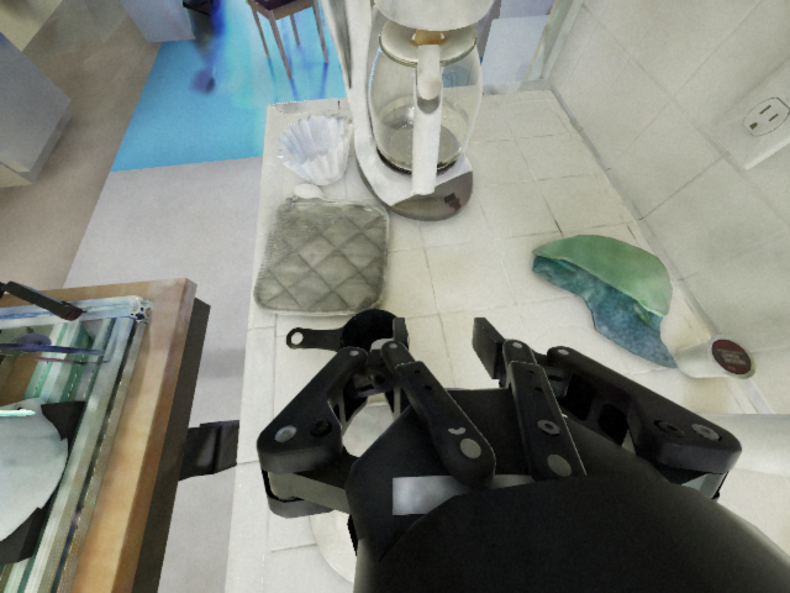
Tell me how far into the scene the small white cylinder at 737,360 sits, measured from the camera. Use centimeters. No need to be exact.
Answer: Around 29 centimeters.
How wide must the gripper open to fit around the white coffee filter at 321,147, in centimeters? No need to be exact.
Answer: Around 12 centimeters.
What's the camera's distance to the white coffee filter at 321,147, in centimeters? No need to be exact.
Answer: Around 48 centimeters.
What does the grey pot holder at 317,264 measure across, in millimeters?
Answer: Around 187 millimeters.
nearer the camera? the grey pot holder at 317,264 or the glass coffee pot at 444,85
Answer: The glass coffee pot.
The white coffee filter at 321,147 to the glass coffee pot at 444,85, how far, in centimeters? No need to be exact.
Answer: Around 28 centimeters.
